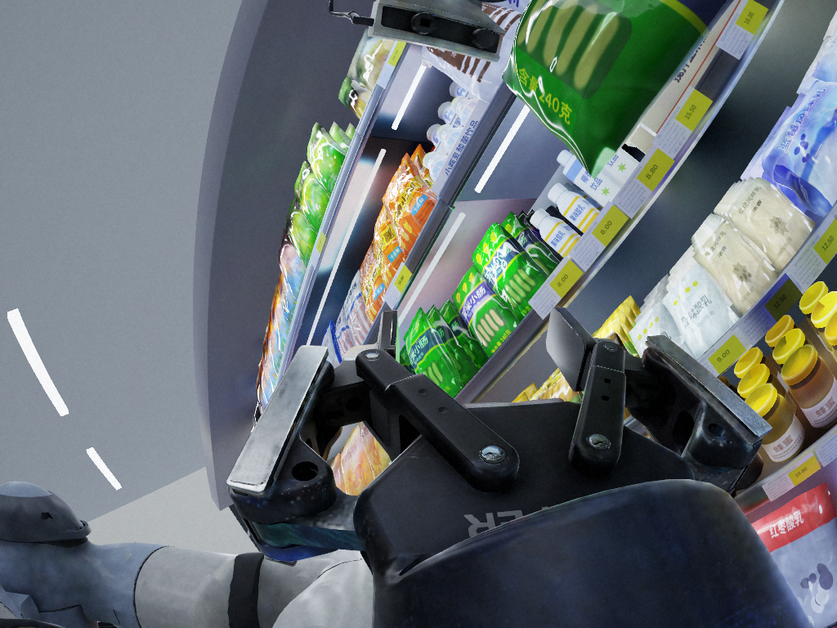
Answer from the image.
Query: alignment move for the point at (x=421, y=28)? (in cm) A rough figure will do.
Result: left: 2 cm and up: 20 cm
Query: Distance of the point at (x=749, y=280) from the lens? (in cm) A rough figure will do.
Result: 33 cm
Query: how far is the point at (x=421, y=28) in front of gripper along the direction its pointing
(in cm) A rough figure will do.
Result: 19 cm
